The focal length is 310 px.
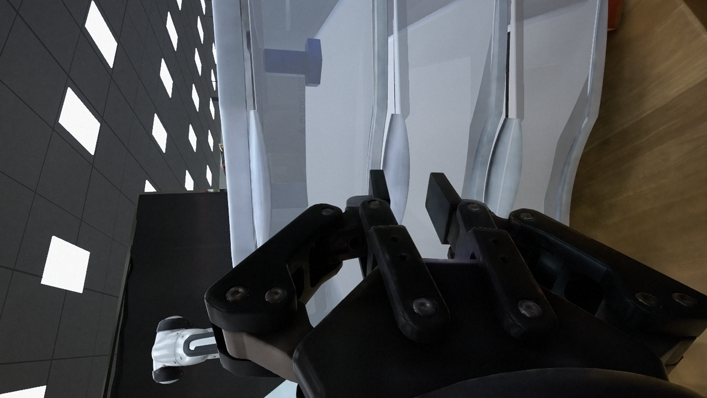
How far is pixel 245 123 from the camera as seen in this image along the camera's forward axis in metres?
0.164

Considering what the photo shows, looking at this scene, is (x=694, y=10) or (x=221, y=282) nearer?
(x=221, y=282)

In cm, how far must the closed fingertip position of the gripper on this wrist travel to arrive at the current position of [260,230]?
8.4

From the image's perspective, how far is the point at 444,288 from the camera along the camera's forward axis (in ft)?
0.288

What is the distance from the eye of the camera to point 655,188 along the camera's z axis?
236 millimetres

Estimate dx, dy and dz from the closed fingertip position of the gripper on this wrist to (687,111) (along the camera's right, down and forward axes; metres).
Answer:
(0.204, -0.054, 0.045)

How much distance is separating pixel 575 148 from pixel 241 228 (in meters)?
0.242

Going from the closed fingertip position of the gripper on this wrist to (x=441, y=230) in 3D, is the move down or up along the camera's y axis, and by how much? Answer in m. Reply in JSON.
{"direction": "down", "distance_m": 0.021}

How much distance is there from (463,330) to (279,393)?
57.4 centimetres

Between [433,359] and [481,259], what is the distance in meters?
0.036

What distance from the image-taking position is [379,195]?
5.36 inches

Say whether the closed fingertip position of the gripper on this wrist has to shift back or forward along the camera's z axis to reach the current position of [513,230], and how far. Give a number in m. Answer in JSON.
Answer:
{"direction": "back", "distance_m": 0.050}

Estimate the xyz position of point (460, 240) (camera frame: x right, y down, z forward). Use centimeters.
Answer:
(4.1, 1.6, 11.7)

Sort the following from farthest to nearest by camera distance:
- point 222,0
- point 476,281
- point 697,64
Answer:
point 697,64 → point 222,0 → point 476,281

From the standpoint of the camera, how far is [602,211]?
27.5cm

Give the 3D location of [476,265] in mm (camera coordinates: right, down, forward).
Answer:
(39, 21, 97)

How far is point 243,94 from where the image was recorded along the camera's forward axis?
6.24 inches

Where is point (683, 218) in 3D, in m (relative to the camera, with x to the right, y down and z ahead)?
(0.234, 0.014, 0.220)

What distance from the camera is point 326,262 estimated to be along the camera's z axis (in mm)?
123

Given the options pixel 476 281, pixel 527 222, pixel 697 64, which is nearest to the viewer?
pixel 476 281

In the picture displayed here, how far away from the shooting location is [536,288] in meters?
0.079

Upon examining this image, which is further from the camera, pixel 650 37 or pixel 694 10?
pixel 650 37

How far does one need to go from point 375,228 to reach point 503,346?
4.7 centimetres

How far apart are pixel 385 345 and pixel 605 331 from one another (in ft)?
0.179

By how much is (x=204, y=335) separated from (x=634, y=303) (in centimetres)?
106.4

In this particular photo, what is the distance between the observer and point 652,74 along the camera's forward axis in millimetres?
235

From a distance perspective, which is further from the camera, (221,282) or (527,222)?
(527,222)
